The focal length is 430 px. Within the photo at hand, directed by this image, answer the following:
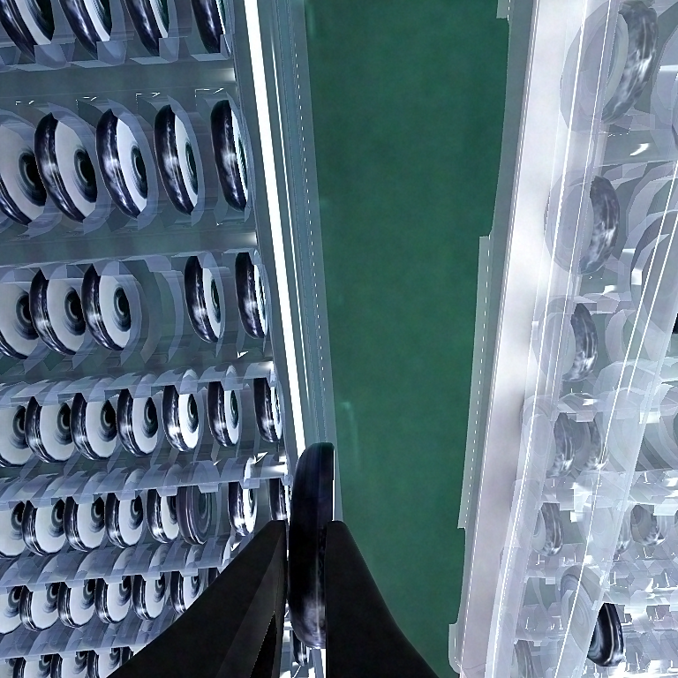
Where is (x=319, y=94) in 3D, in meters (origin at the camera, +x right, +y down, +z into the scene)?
(-0.008, -0.102, 0.178)

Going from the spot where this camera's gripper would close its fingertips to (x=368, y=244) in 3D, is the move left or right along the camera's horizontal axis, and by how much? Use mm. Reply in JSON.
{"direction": "right", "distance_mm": 20}

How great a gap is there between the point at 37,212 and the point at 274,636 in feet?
0.567

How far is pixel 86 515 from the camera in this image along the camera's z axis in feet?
0.698

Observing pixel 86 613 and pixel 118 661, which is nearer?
pixel 86 613

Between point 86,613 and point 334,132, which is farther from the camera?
point 86,613

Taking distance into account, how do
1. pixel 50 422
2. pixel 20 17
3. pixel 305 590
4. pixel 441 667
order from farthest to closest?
pixel 441 667 → pixel 50 422 → pixel 20 17 → pixel 305 590

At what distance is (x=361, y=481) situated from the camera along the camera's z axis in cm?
25.6

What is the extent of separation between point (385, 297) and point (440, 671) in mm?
303

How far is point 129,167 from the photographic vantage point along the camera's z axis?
0.513ft

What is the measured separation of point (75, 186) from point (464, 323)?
18.0 centimetres

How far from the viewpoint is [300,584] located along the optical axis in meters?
0.075

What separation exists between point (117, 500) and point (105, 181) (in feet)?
0.482

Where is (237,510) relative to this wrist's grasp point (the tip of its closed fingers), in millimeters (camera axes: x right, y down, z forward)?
(-43, 43, 125)

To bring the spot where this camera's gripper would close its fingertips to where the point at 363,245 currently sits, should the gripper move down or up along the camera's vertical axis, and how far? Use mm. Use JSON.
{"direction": "up", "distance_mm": 84}

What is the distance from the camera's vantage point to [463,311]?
219 mm

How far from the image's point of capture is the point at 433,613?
30.3 cm

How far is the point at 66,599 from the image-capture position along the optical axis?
225 millimetres

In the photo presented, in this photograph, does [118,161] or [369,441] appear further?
[369,441]

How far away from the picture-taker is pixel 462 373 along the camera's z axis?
0.232 m

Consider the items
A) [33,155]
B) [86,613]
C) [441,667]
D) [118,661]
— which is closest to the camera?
[33,155]

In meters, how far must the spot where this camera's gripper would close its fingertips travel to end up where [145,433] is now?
0.144

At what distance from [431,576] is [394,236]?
22.9 cm

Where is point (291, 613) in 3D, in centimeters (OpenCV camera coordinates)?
(-0.9, 5.0, 7.9)

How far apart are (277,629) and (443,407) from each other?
0.184 m

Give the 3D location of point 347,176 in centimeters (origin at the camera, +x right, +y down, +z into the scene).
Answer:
(0.4, -7.2, 19.1)

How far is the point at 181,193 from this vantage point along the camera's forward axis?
0.156 meters
